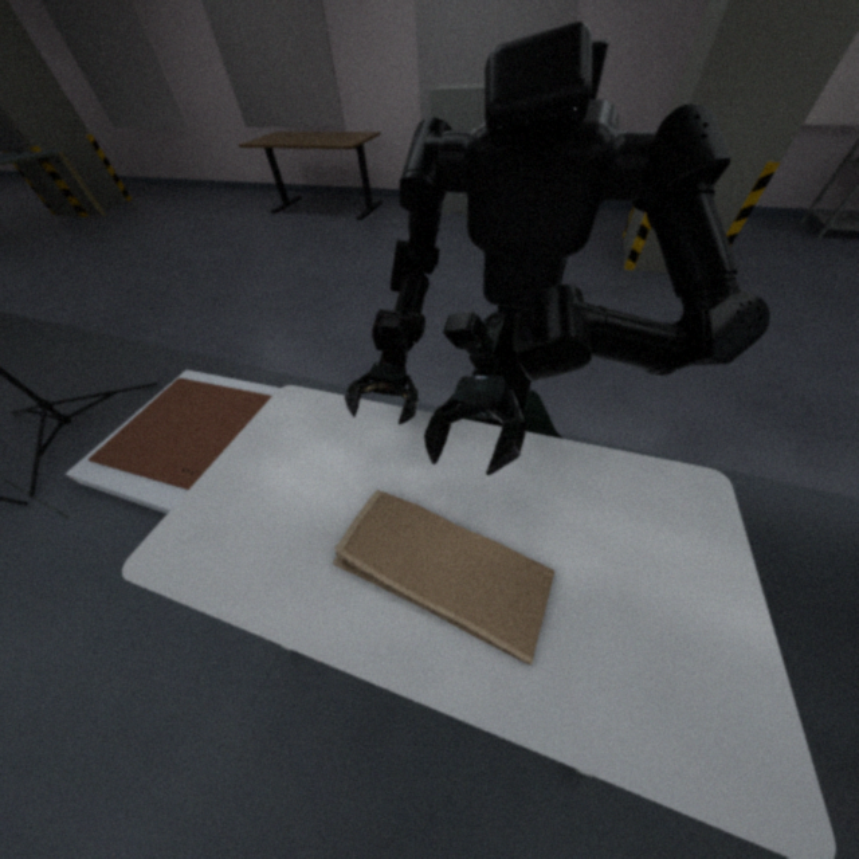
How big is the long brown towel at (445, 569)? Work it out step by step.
Real size ≈ 39.0 cm
Edge pixels: (351, 522), (543, 618)
Size in pixels = sqrt((543 - 351)^2 + (618 - 522)^2) = 215 px
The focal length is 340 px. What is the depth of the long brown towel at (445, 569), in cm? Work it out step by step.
Depth = focal length * real size / size in pixels = 340 * 39.0 / 215 = 61.7 cm
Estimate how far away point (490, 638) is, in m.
0.561
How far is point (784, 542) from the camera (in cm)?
142.0
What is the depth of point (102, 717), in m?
1.157
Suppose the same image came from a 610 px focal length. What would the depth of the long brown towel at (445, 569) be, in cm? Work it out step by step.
Depth = focal length * real size / size in pixels = 610 * 39.0 / 215 = 110.7 cm
